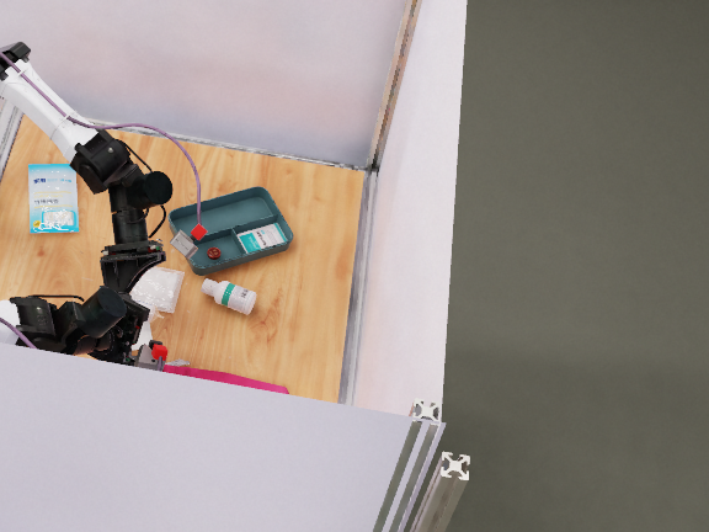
If I'm looking through this camera, how far away is the blue printed packet @ <52, 184>, in metres? Roughly is fine.

2.7 meters

Can you tell how far the white bottle @ <220, 296> is from the camera, in metres? Roughly is fine.

2.6 meters

The blue printed packet @ <52, 184> is how far from the white bottle @ <220, 296>, in metres? Roughly is fine.

0.4 meters

From this vantage point, how far off is the dark green tray @ <228, 216>, in metres? Roughly is fine.

2.8 meters

Please tell me the depth of the spot at <592, 244> as seen from the camera. Answer in metres. Roughly is fine.

3.9 meters

Measure the dark green tray @ <228, 216> to the spot at <524, 382>, straight line. Answer in metres. Roughly is fine.

1.1 meters

In the actual world, the spot at <569, 395> is how far from the spot at <592, 244>, in metres? Roughly is fine.

0.5 meters

How far does the spot at <569, 395> lie from the point of view of this shot, in metres? Roughly is fine.

3.5 meters

